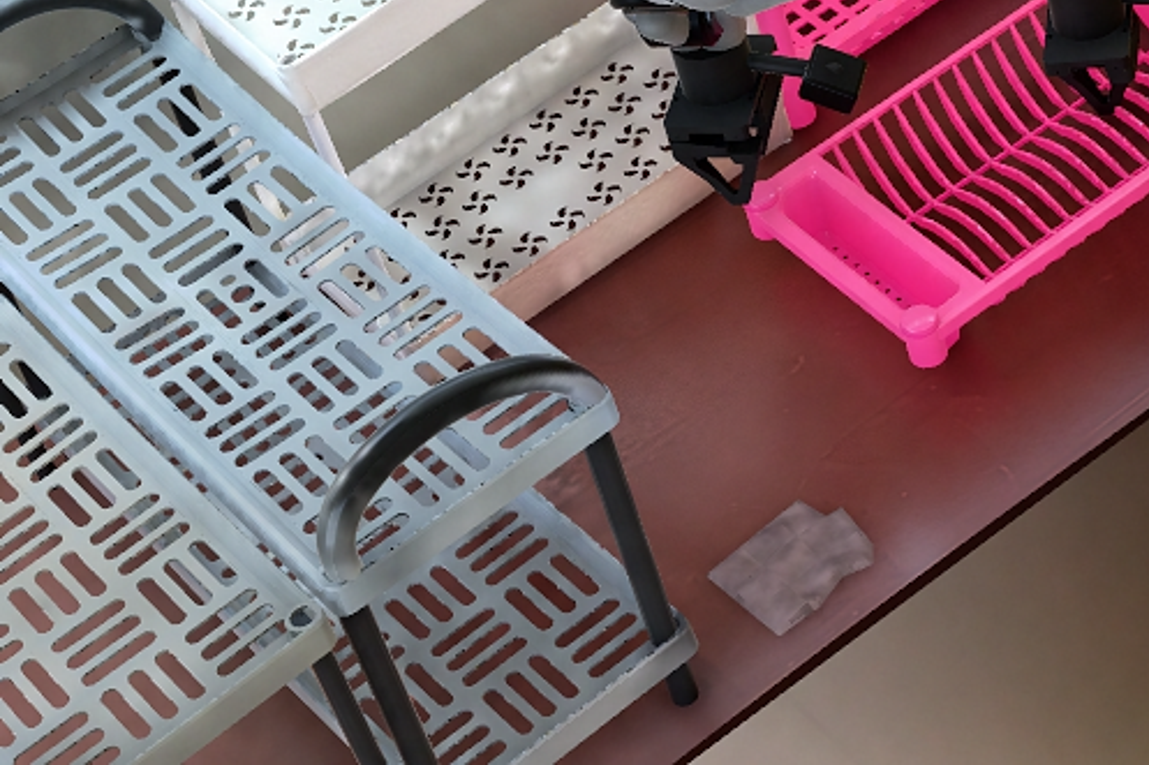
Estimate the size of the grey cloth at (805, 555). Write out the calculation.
True size: about 10.3 cm
Opposite edges: (742, 607), (850, 519)
Size in pixels = sqrt((850 - 742)^2 + (607 - 519)^2) = 139 px
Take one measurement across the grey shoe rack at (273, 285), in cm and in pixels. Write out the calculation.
True size: about 22.4 cm
Opposite edges: (194, 474), (450, 263)
Size in pixels = sqrt((450 - 194)^2 + (474 - 263)^2) = 332 px
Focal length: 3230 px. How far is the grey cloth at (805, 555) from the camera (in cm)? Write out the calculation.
Depth = focal length * true size / size in pixels = 3230 * 10.3 / 139 = 239.3 cm
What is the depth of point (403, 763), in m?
2.153
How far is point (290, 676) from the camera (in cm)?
194.1
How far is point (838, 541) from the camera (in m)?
2.283
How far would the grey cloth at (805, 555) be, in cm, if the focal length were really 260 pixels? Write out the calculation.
Depth = focal length * true size / size in pixels = 260 * 10.3 / 139 = 19.3 cm
